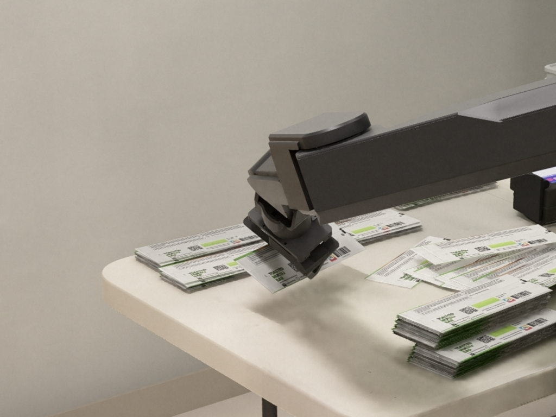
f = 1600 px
> What's the extra depth of the point at [206, 376] beyond the point at [410, 368]? Tell me briefly.
Estimated 1.64 m.
> Of the two, the point at [194, 120] and the point at [371, 217], which is closest to the camera? Tell me briefly.
The point at [371, 217] sits closer.
> Camera distance of the point at [355, 105]? Tell me briefly.
About 3.74 m from the camera.
> How far apart, point to point, are the point at [410, 368] and the point at [355, 105]? Tell me briefly.
Roughly 1.76 m in a straight line.
> Distance to the point at [175, 13] exceeds distance to the point at [386, 292] by how much? Tell me briefly.
Close to 1.10 m.
